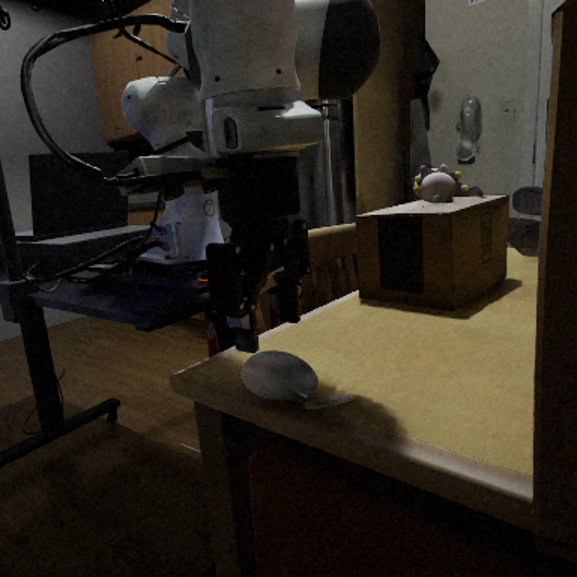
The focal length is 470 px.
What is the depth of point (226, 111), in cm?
35.7
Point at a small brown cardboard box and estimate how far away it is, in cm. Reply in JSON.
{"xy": [407, 265], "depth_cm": 70.4}
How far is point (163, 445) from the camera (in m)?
1.851
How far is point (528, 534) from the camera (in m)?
0.345
